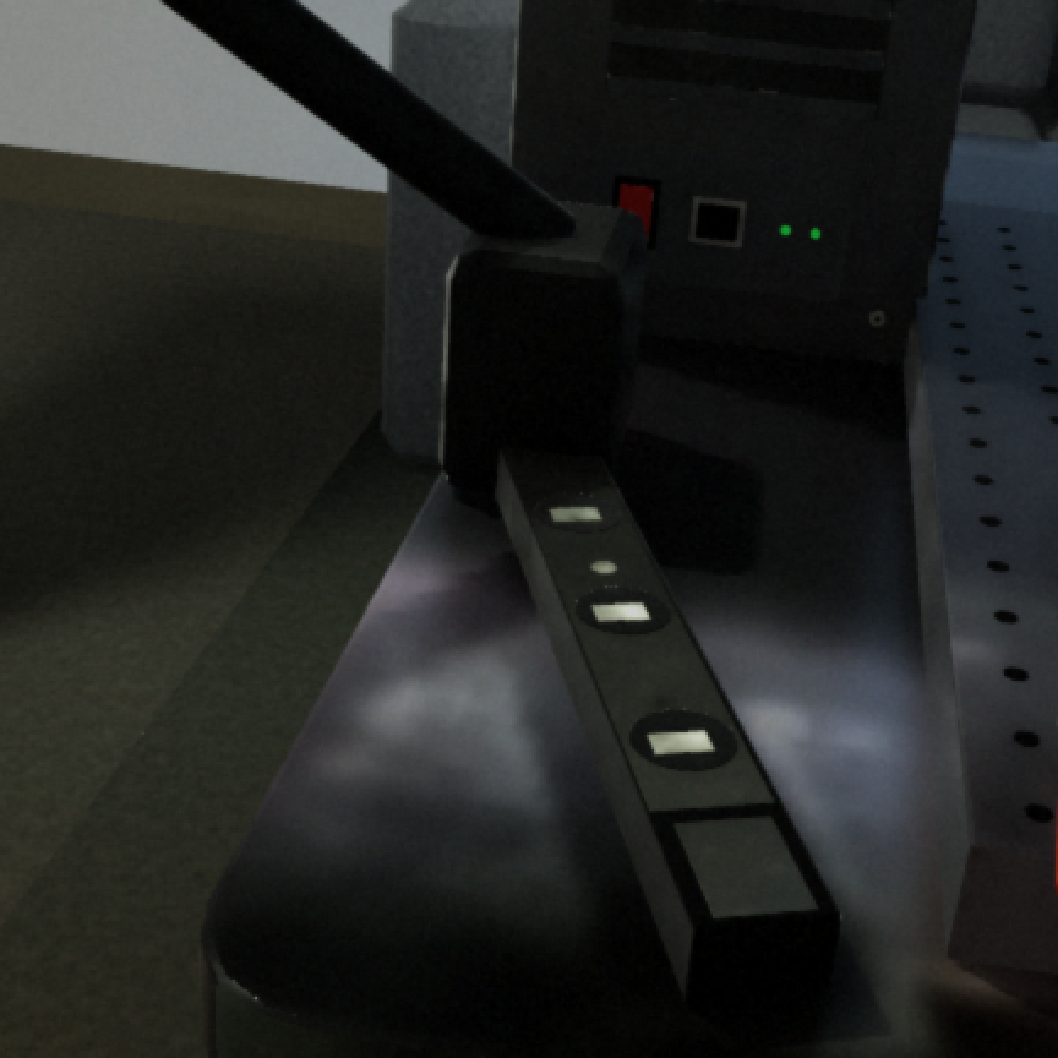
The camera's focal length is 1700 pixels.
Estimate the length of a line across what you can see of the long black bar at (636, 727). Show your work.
Real span ≈ 3.1 cm
Endpoints: (587, 746), (724, 694)
Apparent span = √((724 − 587)² + (746 − 694)²) = 147 px
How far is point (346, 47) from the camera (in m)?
0.42
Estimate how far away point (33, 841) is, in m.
1.46
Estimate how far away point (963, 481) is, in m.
0.44
